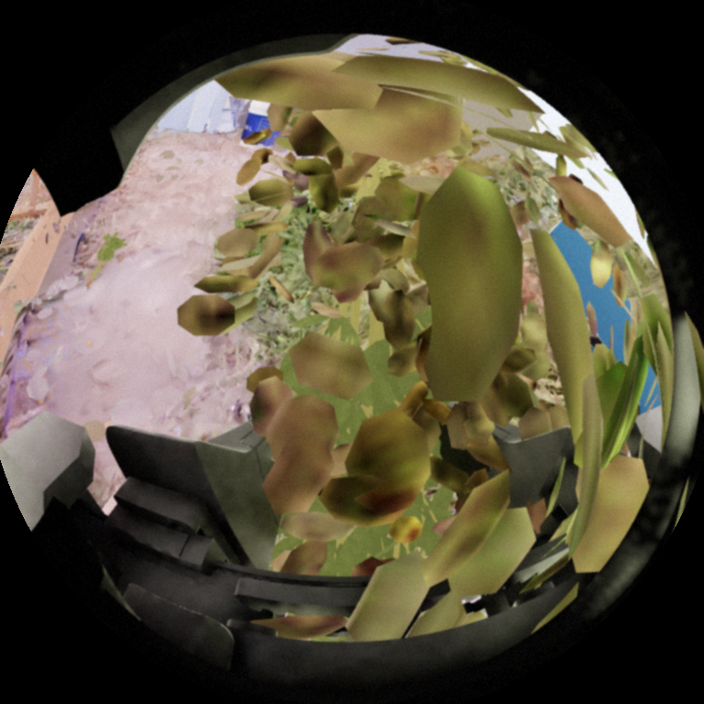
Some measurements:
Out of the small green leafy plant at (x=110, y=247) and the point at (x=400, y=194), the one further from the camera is the small green leafy plant at (x=110, y=247).
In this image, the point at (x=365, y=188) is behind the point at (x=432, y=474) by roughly 2.3 inches.
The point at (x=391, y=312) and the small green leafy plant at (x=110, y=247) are 29.2 inches apart.
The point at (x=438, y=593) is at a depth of 0.9 inches.
